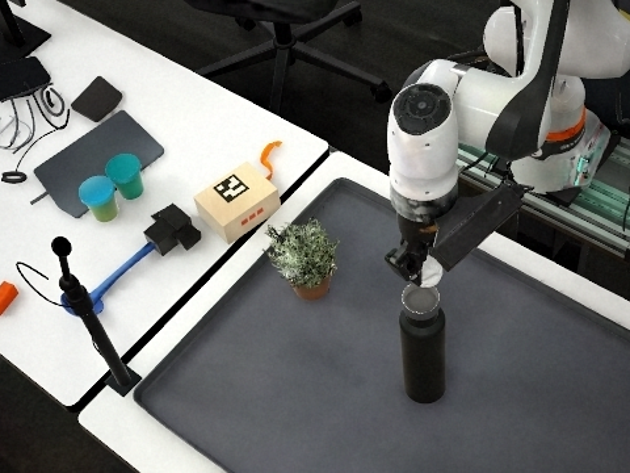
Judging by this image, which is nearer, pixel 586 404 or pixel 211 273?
pixel 586 404

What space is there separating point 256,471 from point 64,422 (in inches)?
43.75

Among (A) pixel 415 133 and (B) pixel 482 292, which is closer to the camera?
(A) pixel 415 133

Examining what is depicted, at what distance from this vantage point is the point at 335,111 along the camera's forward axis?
3160 millimetres

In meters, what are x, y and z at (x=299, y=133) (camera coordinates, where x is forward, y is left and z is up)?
(2.094, 0.032, 0.221)

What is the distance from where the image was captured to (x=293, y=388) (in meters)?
1.717

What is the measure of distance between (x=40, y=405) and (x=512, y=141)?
1.817m

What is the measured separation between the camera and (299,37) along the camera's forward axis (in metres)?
3.166

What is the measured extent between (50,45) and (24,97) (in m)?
0.177

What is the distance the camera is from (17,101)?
88.61 inches

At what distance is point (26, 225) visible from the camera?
2.023m

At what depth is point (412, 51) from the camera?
10.774 feet

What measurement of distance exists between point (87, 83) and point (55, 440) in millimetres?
948

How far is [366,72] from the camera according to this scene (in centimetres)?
310.4

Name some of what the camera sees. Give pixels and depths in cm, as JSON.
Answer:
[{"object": "potted plant", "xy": [301, 262], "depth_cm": 172.1}, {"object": "black flask", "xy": [423, 385], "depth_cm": 161.5}, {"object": "black stand", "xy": [3, 57], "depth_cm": 233.7}, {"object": "wooden box", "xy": [246, 200], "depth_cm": 191.9}]

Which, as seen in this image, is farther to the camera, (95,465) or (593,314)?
(95,465)

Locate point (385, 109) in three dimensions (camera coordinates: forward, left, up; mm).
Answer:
(3139, -225, 406)

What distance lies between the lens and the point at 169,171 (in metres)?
2.070
